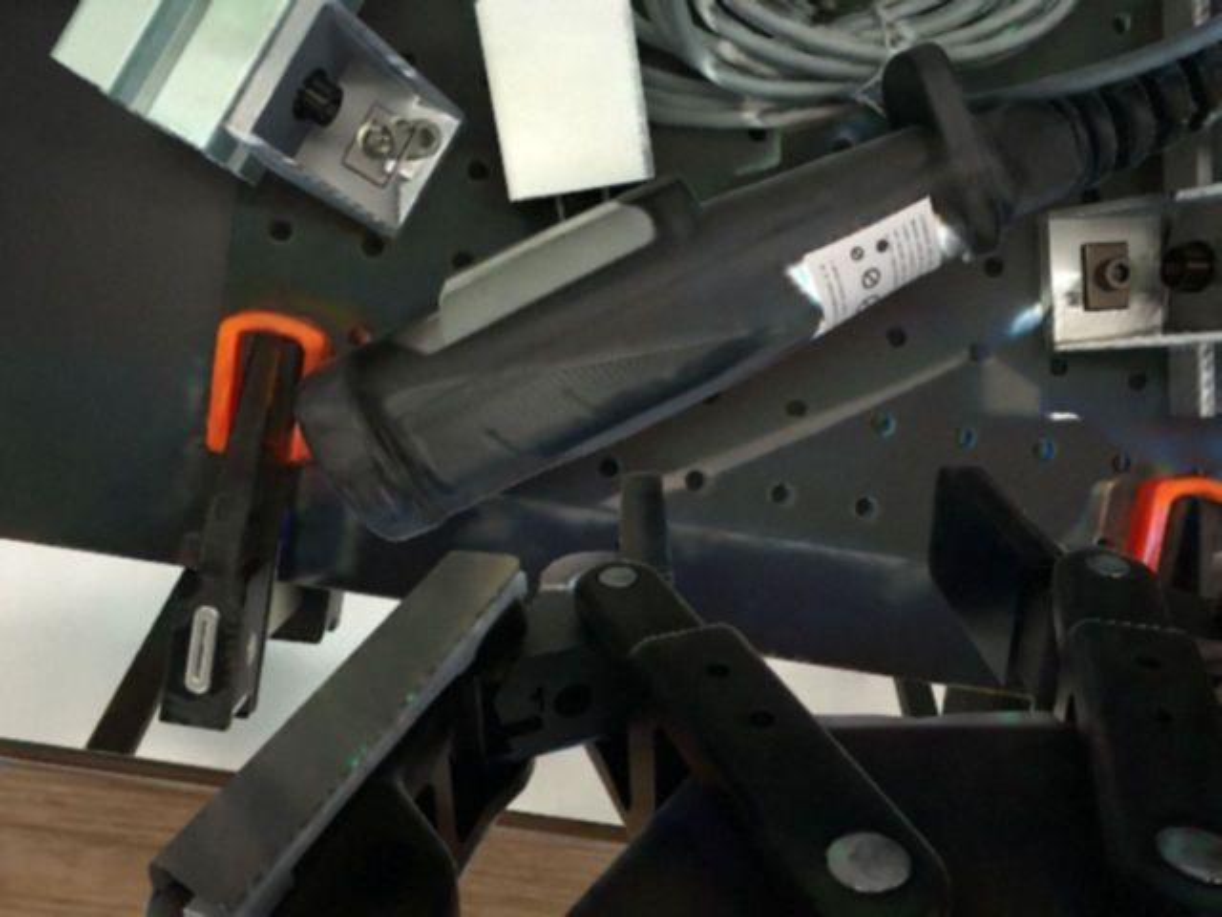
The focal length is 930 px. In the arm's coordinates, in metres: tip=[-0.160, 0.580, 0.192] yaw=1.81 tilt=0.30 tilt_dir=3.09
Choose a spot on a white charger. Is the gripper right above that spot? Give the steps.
White charger: at (552, 54)
Spot straight below the gripper: (699, 468)
Offset right in the image ≈ -0.040 m
Offset up in the image ≈ 0.106 m
Image right, in the arm's axes = (cos(yaw), sin(yaw)) = (cos(1.81), sin(1.81)) = (-0.237, 0.972)
Image up, in the arm's axes = (-sin(yaw), cos(yaw)) = (-0.972, -0.237)
Move = offset right × image right + offset up × image up = -0.040 × (-0.237, 0.972) + 0.106 × (-0.972, -0.237) = (-0.094, -0.064) m
Target = tip + move = (-0.160, 0.580) + (-0.094, -0.064) = (-0.254, 0.516) m
Length of the move = √((-0.094)² + (-0.064)²) = 0.114 m
Lined up (within 0.02 m)? 0.114 ≥ 0.02, so no
